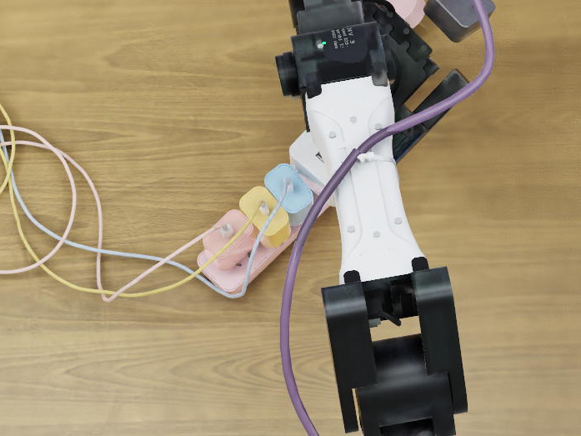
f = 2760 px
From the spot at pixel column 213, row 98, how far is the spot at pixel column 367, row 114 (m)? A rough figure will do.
Around 0.4 metres.
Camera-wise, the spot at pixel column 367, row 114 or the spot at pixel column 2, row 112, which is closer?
Looks like the spot at pixel column 367, row 114.
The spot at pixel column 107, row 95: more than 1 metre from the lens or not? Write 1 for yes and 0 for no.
1
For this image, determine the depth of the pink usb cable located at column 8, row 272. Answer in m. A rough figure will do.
2.4 metres, roughly.
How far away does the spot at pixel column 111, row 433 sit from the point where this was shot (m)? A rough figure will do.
I'd say 2.3 metres.
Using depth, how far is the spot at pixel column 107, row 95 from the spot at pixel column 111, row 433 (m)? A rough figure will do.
~0.3 metres
